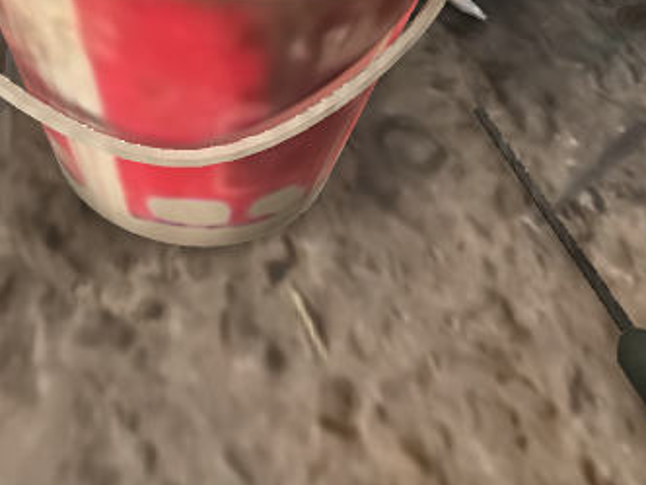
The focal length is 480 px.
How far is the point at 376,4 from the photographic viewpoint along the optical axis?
159 mm

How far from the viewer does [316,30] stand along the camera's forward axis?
151 mm

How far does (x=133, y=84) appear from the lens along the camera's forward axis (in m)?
0.15

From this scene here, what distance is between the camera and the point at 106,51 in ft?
0.47

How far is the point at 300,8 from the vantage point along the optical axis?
5.54 inches

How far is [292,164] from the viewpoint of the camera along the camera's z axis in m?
0.21

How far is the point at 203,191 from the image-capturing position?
0.20m

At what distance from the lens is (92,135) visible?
0.13 metres
